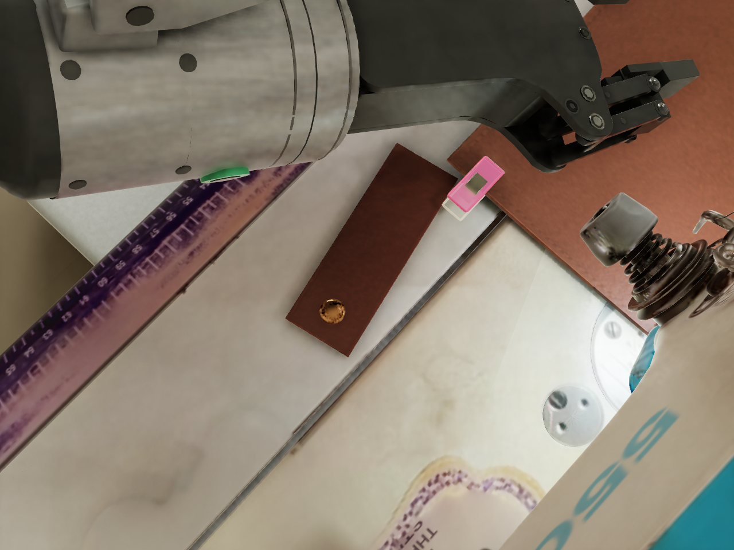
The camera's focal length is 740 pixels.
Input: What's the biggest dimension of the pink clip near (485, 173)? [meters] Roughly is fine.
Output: close to 0.03 m
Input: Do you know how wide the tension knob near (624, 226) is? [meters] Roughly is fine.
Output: About 0.01 m, judging by the image.
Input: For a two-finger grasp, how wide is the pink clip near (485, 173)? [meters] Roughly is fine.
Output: About 0.01 m across.
